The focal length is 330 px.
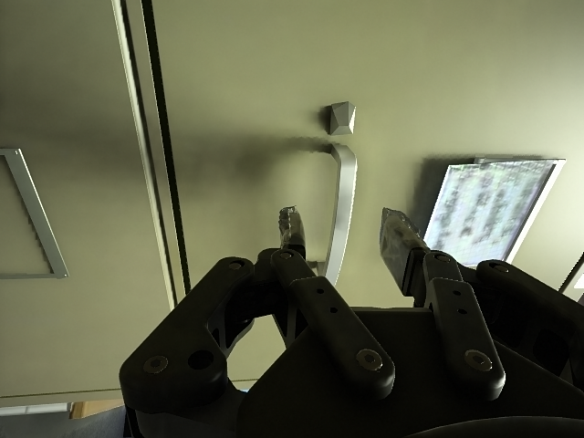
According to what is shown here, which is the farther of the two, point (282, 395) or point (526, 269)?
point (526, 269)

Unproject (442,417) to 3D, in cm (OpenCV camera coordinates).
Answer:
(3.1, 4.1, 6.9)

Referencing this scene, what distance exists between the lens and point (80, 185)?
183 millimetres

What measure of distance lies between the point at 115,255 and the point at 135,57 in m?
0.121

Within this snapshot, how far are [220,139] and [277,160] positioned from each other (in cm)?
3.4

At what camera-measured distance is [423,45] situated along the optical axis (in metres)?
0.164

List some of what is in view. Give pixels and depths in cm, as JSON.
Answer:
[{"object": "paper label", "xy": [490, 205], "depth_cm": 21.5}]

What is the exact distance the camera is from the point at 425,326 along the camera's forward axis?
0.310ft

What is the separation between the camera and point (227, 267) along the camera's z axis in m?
0.116

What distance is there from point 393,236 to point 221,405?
10.9 cm

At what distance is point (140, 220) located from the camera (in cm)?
19.9

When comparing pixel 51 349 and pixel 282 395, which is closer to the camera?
pixel 282 395

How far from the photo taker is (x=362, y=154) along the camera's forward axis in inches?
7.56

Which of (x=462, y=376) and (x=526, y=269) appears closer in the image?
(x=462, y=376)

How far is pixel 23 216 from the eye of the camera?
189 millimetres

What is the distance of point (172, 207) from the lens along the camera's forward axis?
19.7 cm

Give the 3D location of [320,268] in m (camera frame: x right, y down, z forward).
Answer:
(0.020, 0.034, 0.226)
